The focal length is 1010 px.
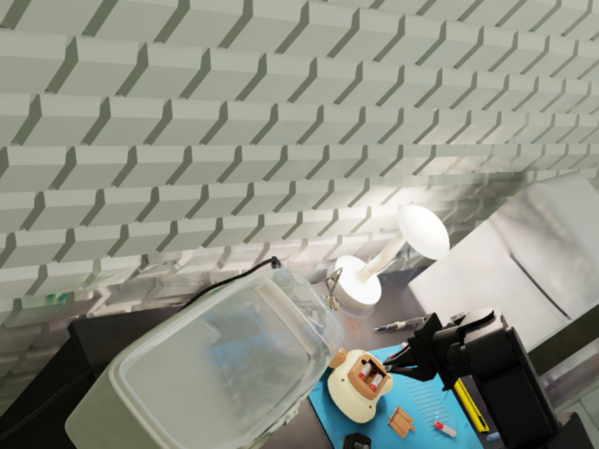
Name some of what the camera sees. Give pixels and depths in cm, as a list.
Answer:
- yellow utility knife (465, 397): 174.0 cm
- brown battery cover (402, 427): 161.1 cm
- white desk lamp (352, 291): 170.0 cm

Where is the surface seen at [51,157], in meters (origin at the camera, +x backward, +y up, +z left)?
(-1.076, 0.071, 0.265)

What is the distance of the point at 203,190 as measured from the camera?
4.352ft

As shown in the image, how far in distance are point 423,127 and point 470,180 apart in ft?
1.094

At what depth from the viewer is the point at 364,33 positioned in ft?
3.746

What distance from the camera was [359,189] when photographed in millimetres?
1543

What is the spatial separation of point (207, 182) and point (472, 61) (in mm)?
386

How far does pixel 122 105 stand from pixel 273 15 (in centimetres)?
18.4

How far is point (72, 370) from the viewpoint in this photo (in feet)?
4.557

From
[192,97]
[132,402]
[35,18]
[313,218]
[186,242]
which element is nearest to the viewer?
[35,18]

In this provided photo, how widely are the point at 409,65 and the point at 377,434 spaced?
613 mm

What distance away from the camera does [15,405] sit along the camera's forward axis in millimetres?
1500

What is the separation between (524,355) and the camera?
1.357 m

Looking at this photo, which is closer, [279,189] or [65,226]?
[65,226]

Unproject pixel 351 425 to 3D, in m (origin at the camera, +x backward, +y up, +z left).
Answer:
(-1.549, -0.309, -0.080)

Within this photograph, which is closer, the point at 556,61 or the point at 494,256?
the point at 556,61

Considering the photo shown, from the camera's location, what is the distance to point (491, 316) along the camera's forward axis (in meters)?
1.418

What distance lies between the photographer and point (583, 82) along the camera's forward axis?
1.622 m
